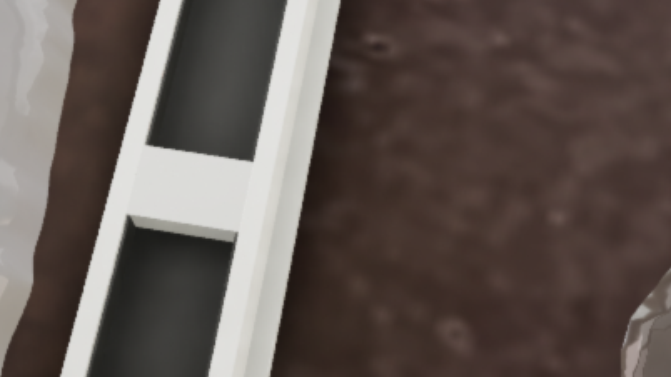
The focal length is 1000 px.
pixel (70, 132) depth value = 15 centimeters.
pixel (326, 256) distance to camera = 15 centimeters.
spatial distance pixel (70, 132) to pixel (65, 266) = 2 centimeters.
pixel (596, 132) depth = 15 centimeters.
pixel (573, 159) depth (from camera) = 15 centimeters.
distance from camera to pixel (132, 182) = 13 centimeters.
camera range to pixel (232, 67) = 14 centimeters.
